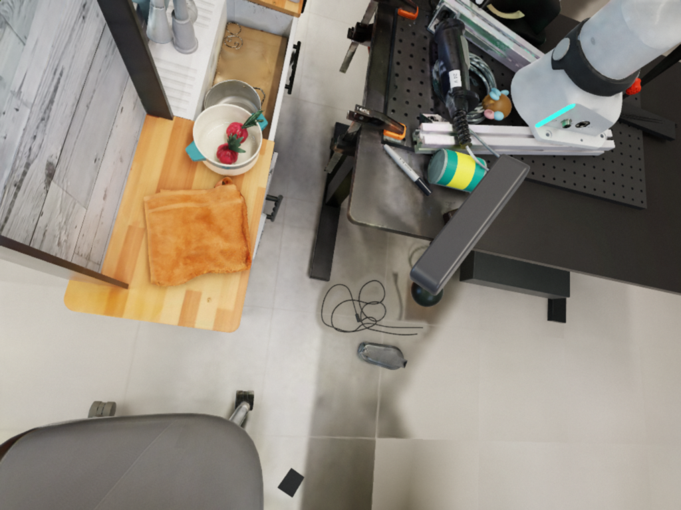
From where this photo was taken, how far away is the can at <457, 170> (centimetres)?
65.5 cm
From where this photo was taken, how far away is the pen at <424, 186> (centimetres)?
68.8 cm
From where this photo was taken, how far away is the radish at <229, 155> (centimetres)?
72.5 cm
From where this photo was taken, how far away is the spot at pixel <366, 365> (centimetres)?
134.4 cm
From where this photo was taken, how far away is the orange cloth at <190, 250> (centimetres)?
69.3 cm
